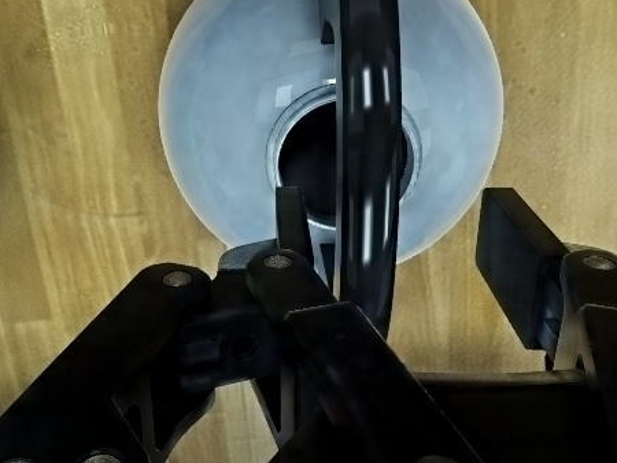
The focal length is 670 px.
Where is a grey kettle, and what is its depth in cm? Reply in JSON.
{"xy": [358, 110], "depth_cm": 15.8}
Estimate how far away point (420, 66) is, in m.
0.21
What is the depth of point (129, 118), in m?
0.31
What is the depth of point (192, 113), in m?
0.23
